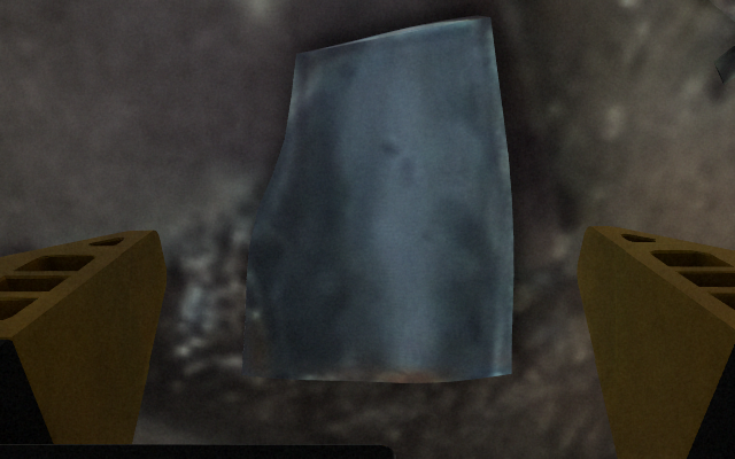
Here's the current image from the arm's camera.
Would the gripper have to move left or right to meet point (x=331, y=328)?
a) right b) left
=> b) left
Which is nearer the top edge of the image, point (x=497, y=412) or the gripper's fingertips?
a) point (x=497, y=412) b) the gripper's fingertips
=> b) the gripper's fingertips
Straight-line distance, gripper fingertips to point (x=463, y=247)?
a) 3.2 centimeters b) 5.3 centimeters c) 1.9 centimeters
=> a) 3.2 centimeters
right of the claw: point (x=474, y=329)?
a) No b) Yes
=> b) Yes
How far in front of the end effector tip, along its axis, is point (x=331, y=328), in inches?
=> 0.8 inches
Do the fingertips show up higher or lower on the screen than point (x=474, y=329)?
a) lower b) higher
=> b) higher
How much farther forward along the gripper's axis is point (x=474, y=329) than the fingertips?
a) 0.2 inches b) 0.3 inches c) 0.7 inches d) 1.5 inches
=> c) 0.7 inches
